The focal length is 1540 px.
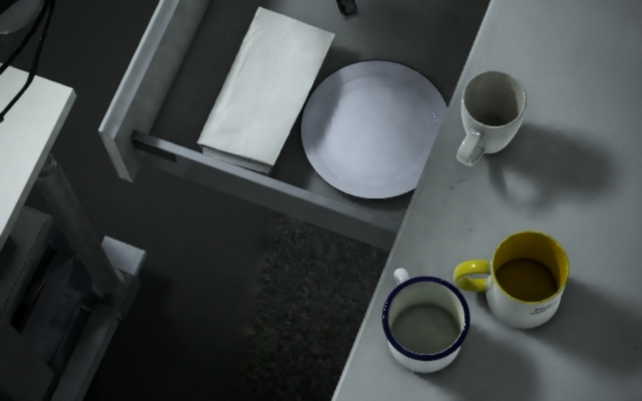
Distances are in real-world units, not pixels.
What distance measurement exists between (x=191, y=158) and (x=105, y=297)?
0.66m

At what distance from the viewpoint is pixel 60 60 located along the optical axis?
284.4 centimetres

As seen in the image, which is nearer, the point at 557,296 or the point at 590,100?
the point at 557,296

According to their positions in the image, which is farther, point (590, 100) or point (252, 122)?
point (252, 122)

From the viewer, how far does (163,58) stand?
77.59 inches

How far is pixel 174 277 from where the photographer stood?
8.824ft

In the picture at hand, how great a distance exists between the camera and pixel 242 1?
82.10 inches

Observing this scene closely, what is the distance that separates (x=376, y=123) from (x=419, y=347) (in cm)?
40.4

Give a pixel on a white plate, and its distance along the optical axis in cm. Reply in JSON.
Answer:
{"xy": [368, 148], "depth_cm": 199.8}

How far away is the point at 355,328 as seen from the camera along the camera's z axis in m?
2.64

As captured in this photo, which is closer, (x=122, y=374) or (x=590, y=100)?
(x=590, y=100)

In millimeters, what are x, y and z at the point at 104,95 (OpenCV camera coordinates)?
(-394, -191, 2816)

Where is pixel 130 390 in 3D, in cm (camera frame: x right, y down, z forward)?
(-32.3, 32.3, 262.3)

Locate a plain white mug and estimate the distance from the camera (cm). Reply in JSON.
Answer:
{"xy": [486, 122], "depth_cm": 178.9}

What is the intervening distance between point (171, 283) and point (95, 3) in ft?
1.87

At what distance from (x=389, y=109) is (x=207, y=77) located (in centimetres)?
24.7

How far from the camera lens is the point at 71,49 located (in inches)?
112.25

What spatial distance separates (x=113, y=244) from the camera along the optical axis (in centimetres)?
261.2

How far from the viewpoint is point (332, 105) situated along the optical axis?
2021 mm
